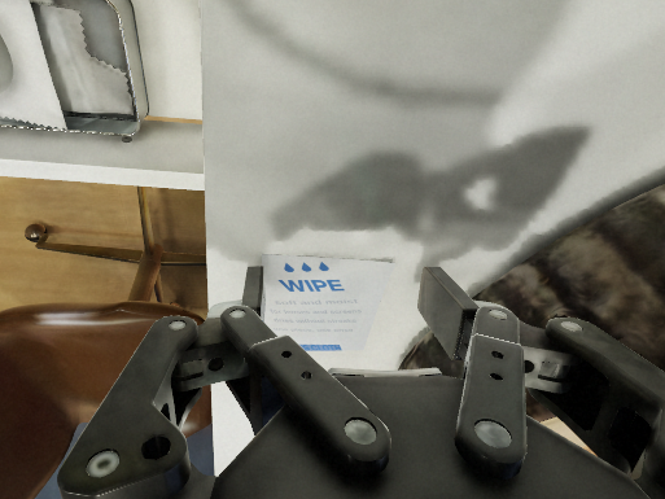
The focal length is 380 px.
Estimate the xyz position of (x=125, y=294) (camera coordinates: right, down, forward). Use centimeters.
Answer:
(-75.4, 16.4, 124.5)

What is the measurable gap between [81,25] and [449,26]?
0.215m

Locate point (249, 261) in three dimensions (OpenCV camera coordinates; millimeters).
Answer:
(-38, 5, 164)

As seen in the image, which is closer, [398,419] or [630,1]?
[398,419]

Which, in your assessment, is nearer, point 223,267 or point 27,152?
point 223,267

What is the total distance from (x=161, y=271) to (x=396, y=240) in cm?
119.2

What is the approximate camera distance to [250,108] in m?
0.117

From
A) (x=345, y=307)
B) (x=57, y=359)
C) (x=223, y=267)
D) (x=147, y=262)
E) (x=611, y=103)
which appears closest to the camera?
(x=611, y=103)

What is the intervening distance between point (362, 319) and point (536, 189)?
9.4 cm

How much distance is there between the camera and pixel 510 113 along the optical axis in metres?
0.132

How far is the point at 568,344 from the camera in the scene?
122 millimetres

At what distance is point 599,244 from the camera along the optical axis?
15.8 centimetres

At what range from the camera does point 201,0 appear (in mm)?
96

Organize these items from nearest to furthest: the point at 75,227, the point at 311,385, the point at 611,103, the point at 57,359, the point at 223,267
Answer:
the point at 311,385, the point at 611,103, the point at 223,267, the point at 57,359, the point at 75,227

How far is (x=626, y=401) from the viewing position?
0.350 feet

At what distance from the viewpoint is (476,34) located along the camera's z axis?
114mm

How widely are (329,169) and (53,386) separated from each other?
945 millimetres

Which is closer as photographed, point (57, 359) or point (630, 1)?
point (630, 1)

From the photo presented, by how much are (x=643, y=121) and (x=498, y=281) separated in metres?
0.074

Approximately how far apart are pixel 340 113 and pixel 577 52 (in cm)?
6.7

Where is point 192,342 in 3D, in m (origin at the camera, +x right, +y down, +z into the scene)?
(-0.043, 0.028, 0.107)

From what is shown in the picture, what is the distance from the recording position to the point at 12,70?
0.199 m

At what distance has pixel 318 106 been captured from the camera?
0.120 m
